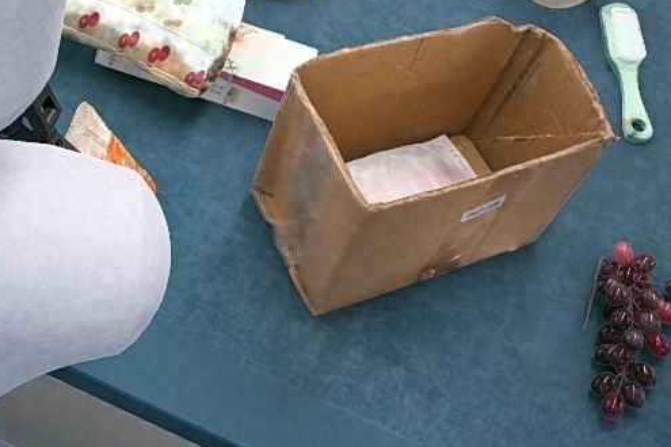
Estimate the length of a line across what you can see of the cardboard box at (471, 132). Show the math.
Physical size ~ 29.3 cm
Endpoints: (256, 206), (594, 91)
Apparent size = sqrt((594 - 256)**2 + (206 - 91)**2) = 357 px
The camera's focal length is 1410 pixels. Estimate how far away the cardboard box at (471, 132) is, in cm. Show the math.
Depth = focal length * physical size / apparent size = 1410 * 29.3 / 357 = 115.7 cm
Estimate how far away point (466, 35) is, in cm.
115.7
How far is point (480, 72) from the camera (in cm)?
119.8
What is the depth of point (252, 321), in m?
1.11
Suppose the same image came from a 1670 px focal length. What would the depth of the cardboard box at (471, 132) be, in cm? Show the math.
Depth = focal length * physical size / apparent size = 1670 * 29.3 / 357 = 137.1 cm
